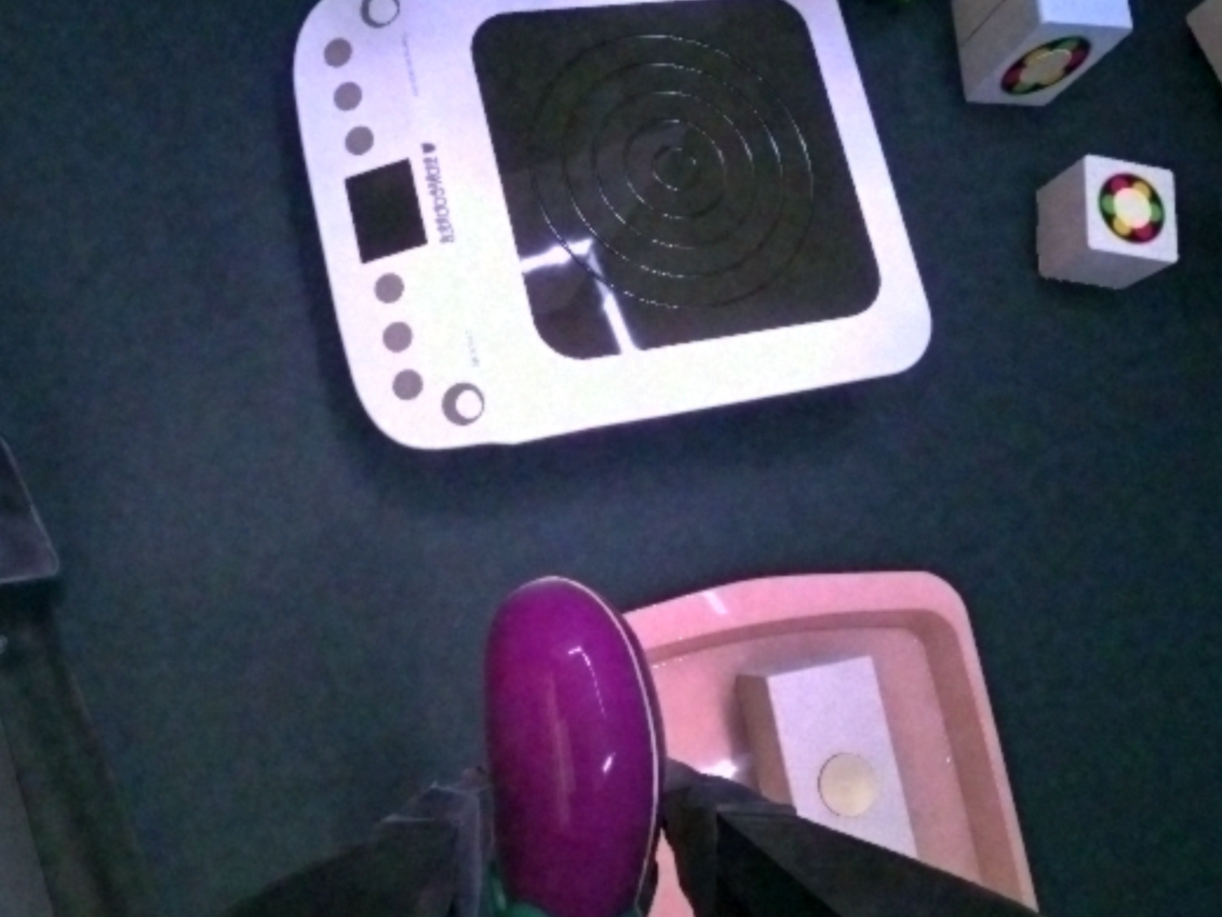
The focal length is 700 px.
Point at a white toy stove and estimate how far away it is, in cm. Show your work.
Position in the image: (492, 273)
Edges: (319, 233), (876, 131)
Span in pixels = √((876 - 319)² + (233 - 131)²) = 566 px
Physical span ≈ 18.2 cm
Depth = focal length × physical span / span in pixels = 700 × 18.2 / 566 = 22.5 cm
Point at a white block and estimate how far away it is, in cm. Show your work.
Position in the image: (1117, 243)
Edges: (1106, 158), (1106, 286)
Span in pixels = 286 - 158 = 128 px
Physical span ≈ 4.6 cm
Depth = focal length × physical span / span in pixels = 700 × 4.6 / 128 = 25.2 cm
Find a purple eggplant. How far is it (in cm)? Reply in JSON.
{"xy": [645, 904], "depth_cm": 12.4}
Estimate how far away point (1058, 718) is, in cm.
25.2
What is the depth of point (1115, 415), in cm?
27.2
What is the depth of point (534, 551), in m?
0.231
